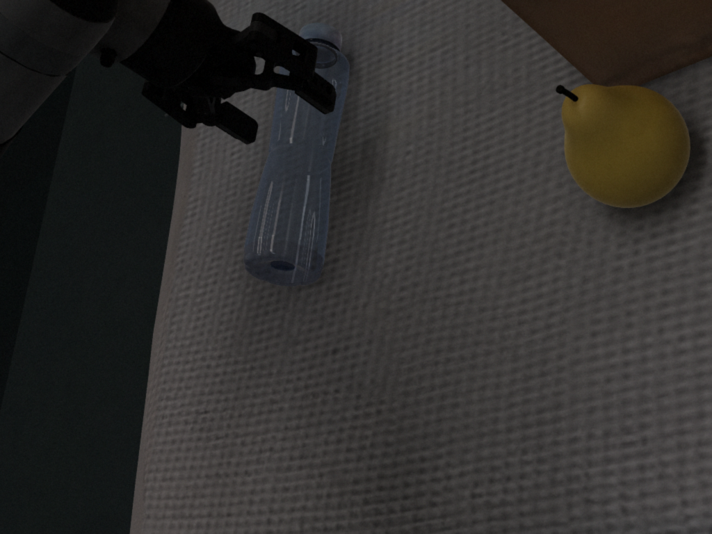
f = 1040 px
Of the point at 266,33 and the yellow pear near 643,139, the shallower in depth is the yellow pear near 643,139.
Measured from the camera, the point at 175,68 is 76 centimeters away.
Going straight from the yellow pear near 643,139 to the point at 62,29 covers 34 centimeters.
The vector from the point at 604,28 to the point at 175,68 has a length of 30 centimeters.
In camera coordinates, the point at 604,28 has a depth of 65 centimeters.
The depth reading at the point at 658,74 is 69 centimeters.
